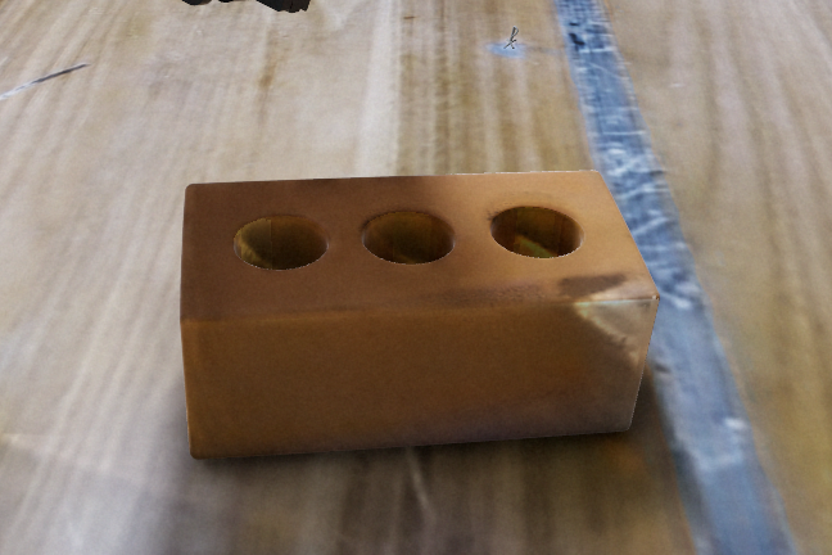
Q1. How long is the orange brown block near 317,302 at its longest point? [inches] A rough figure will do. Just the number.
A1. 4

